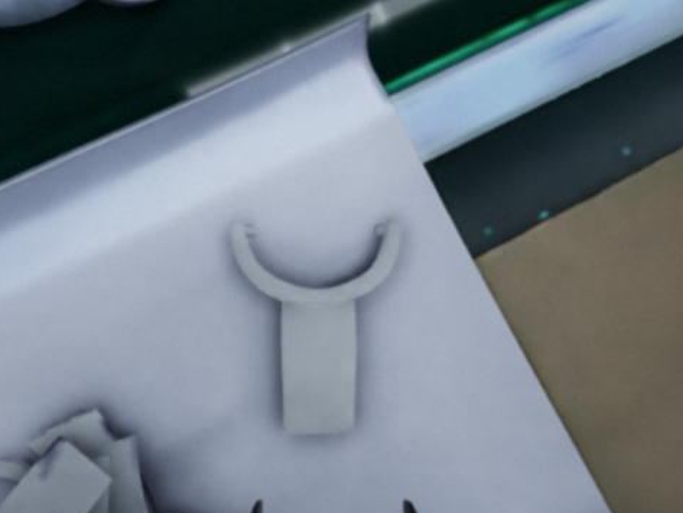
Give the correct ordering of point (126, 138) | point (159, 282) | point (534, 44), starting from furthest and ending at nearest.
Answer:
point (534, 44) > point (159, 282) > point (126, 138)

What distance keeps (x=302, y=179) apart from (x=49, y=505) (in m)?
0.150

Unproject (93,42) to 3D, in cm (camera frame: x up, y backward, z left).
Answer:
(10.2, -17.4, 11.8)

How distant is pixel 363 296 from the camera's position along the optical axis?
175 millimetres

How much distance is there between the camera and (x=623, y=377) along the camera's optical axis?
18.9 centimetres

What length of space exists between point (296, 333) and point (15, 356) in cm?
11.5

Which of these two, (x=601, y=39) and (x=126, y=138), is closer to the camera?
(x=126, y=138)

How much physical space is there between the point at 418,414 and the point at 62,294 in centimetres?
15.7

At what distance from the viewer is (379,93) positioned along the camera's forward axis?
17.3 centimetres

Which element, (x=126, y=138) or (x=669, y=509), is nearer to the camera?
(x=126, y=138)

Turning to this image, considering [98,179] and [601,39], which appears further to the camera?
[601,39]

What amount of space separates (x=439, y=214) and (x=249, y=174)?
0.280 feet

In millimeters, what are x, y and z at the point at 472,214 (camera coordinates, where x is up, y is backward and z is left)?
(20, -185, -59)

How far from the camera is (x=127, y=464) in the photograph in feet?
0.500

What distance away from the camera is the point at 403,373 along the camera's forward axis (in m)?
0.177

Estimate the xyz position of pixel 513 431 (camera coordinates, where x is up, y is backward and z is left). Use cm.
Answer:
(-7.4, -18.2, -7.3)

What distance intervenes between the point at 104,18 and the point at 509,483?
27.8 cm

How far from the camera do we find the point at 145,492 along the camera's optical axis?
16.2 cm

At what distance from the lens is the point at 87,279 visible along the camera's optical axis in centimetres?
15.8

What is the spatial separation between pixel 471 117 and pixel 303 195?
85 millimetres

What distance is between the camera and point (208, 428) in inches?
6.59

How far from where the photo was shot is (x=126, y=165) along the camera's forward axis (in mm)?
148

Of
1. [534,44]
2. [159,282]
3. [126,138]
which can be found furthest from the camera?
[534,44]
